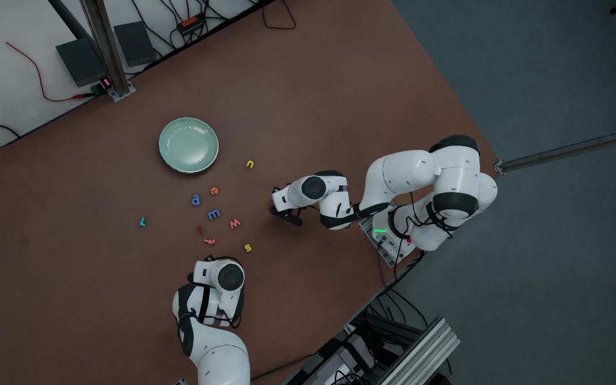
### For the green plate at (185,148) and the surface at (445,228), whose distance to the camera is larger?
The green plate at (185,148) is further.

### For the surface at (292,56) and the surface at (223,328), whose distance to the camera is larger?
The surface at (292,56) is further.

### For the surface at (457,367) and the green electronic component at (101,86), whose distance to the camera is larger?
The surface at (457,367) is further.

